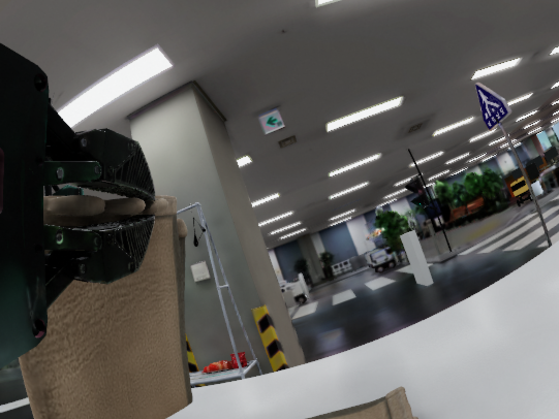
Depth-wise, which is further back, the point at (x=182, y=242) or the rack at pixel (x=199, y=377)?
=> rack at pixel (x=199, y=377)
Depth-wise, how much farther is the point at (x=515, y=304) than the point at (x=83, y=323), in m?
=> 0.114
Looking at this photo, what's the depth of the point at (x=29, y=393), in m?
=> 0.105
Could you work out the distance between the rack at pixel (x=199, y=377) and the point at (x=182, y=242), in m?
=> 1.822
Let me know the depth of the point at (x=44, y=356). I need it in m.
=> 0.119
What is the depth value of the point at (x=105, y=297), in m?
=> 0.180
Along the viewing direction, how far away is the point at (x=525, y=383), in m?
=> 0.138
